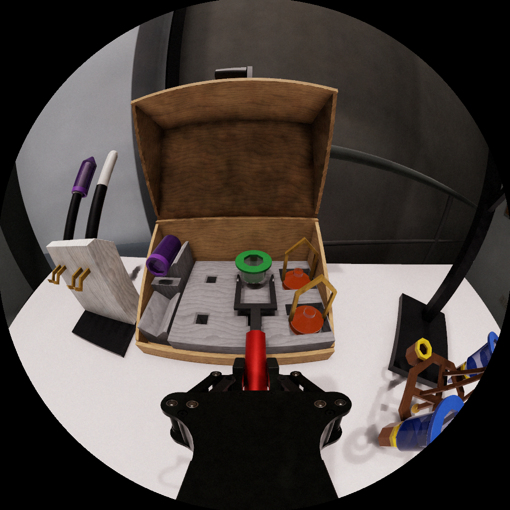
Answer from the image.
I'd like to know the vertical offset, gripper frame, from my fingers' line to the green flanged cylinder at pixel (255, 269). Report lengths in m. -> 0.081 meters up.
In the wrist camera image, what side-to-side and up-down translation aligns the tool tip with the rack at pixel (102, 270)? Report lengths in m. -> 0.167 meters to the left, then 0.074 meters up.
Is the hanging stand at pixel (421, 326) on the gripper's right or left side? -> Right.
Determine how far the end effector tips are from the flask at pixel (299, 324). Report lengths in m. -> 0.069 meters.
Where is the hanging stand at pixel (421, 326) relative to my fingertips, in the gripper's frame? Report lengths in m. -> 0.254 meters to the right, then 0.014 meters down, then 0.052 meters forward.
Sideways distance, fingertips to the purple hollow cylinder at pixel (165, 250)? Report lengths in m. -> 0.106 meters to the left.
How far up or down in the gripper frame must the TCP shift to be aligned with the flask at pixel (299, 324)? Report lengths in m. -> 0.023 meters up.
